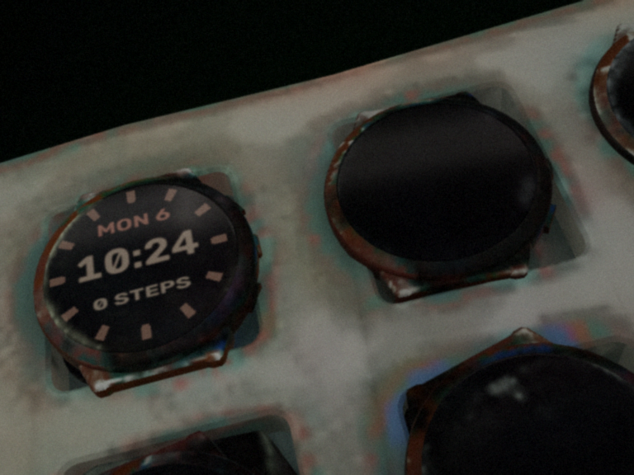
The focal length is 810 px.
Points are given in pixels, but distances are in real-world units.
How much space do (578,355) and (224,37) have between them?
0.199 meters

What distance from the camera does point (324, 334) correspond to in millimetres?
182

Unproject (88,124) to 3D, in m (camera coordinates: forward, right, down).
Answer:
(0.298, -0.084, -0.041)

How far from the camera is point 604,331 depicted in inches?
6.79

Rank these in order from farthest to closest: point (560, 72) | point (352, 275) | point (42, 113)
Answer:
point (42, 113) → point (560, 72) → point (352, 275)

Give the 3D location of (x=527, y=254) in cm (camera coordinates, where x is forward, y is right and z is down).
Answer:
(18.3, 4.7, 0.4)

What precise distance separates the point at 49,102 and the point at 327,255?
0.538 feet

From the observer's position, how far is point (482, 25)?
297 mm

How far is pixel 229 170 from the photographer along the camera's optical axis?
0.695ft

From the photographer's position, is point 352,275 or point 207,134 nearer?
point 352,275

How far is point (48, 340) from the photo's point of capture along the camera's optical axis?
191 mm

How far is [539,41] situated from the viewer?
0.731 ft

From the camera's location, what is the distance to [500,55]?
0.222 meters

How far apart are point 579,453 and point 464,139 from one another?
8.0 cm

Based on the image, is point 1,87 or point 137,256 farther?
point 1,87

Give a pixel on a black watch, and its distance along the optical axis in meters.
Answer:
[115, 316], 0.183 meters

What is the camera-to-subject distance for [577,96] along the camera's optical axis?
21.0 centimetres

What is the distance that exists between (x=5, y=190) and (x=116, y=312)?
0.199 feet
